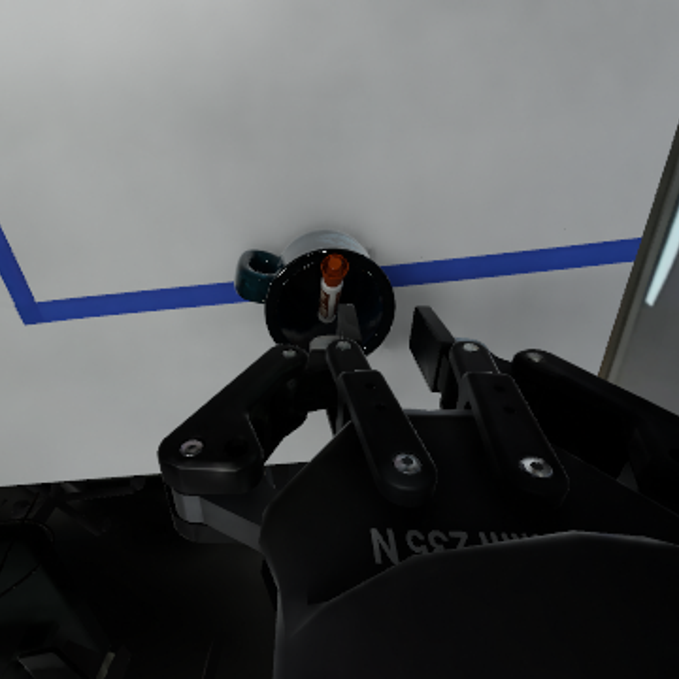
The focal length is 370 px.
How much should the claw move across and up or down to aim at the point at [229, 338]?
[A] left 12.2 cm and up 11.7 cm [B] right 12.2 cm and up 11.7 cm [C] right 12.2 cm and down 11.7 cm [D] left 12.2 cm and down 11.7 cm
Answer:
[D]
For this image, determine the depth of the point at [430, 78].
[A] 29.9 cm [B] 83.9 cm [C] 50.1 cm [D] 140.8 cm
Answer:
[A]
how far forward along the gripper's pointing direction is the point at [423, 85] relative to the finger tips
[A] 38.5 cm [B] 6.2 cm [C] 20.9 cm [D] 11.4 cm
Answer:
[C]
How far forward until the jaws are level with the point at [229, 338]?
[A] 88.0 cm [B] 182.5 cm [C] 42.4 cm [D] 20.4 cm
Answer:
[D]
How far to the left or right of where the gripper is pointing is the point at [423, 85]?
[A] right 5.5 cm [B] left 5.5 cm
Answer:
[A]
